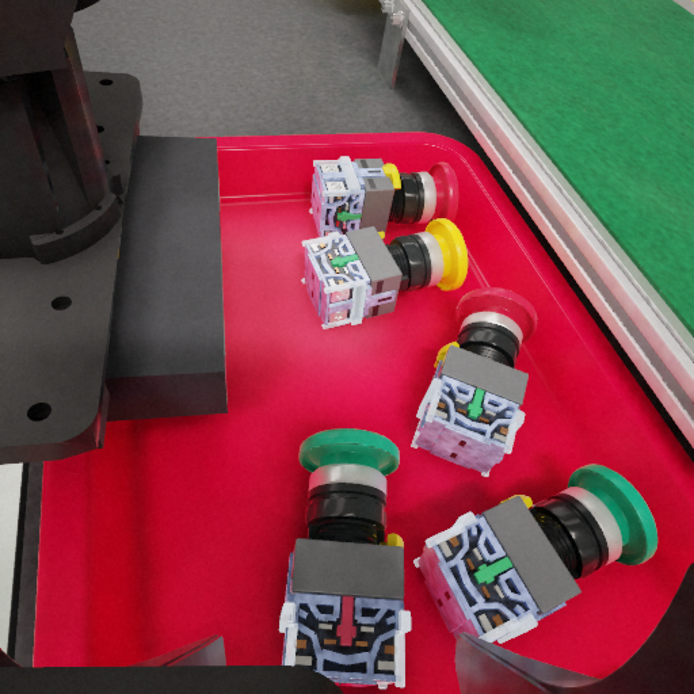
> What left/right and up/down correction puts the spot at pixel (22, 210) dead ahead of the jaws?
9.9 cm to the left, 11.2 cm up
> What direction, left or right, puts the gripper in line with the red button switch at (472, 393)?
right
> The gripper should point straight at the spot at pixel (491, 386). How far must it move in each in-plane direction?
6.3 cm to the right, 3.5 cm up
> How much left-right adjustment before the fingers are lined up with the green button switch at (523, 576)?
6.1 cm to the right
